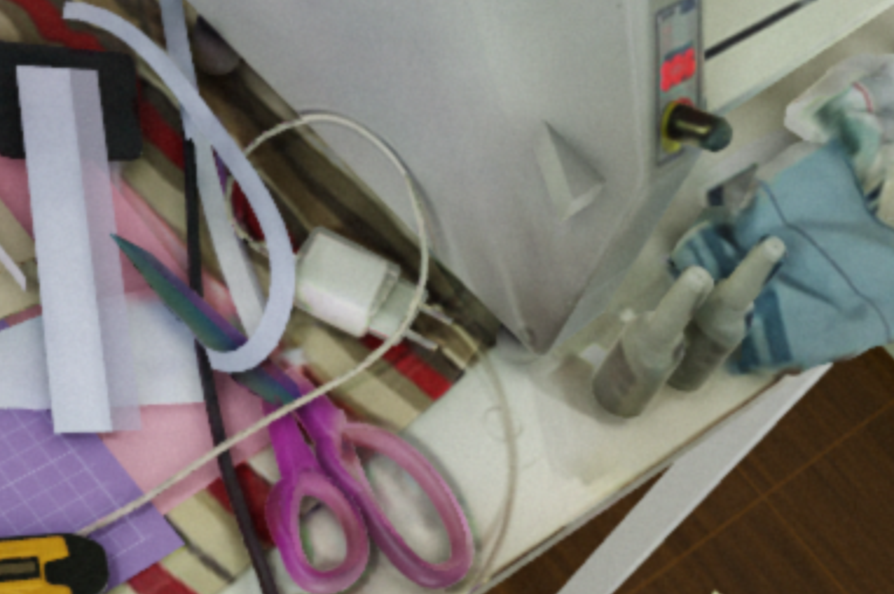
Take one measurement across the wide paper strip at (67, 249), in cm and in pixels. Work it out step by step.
Physical size ≈ 3.4 cm
Endpoints: (37, 253), (116, 243)
Size in the image = √((116 − 37)² + (253 − 243)²) = 80 px
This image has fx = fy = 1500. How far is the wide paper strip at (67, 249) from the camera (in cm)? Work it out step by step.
Distance = focal length × physical size ÷ size in the image = 1500 × 3.4 ÷ 80 = 63.8 cm
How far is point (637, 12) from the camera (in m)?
0.562
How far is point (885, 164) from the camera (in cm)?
87.6
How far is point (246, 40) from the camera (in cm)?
71.0
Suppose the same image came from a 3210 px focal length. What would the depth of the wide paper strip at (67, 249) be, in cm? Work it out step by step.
Distance = focal length × physical size ÷ size in the image = 3210 × 3.4 ÷ 80 = 136.4 cm
